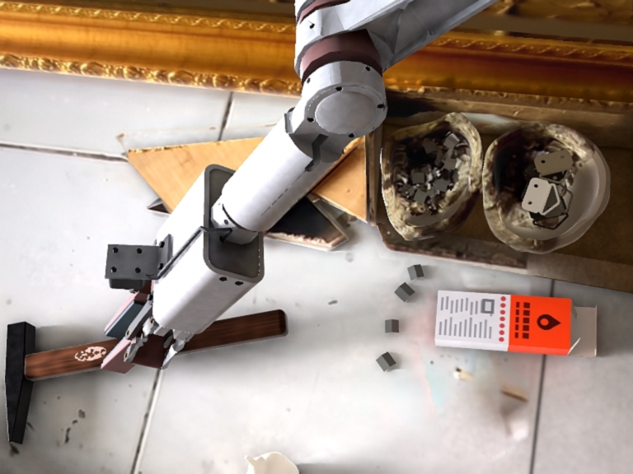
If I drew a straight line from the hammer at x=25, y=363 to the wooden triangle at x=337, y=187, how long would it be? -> 29.7 centimetres
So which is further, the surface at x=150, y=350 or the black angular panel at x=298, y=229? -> The black angular panel at x=298, y=229
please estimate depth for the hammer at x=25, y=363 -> 68.5 centimetres
